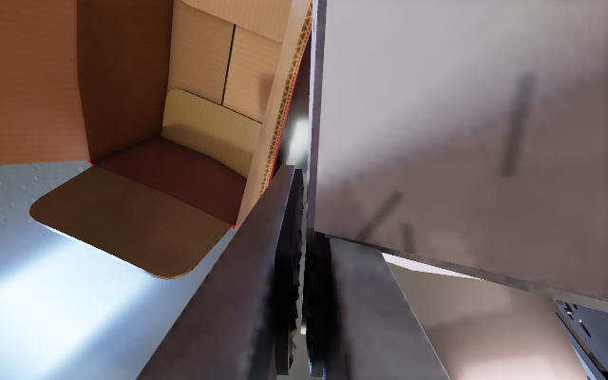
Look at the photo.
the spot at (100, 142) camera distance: 349 mm
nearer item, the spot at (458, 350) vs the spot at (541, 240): the spot at (541, 240)
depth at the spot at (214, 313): 24 mm
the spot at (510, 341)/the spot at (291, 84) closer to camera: the spot at (291, 84)
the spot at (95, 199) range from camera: 306 mm
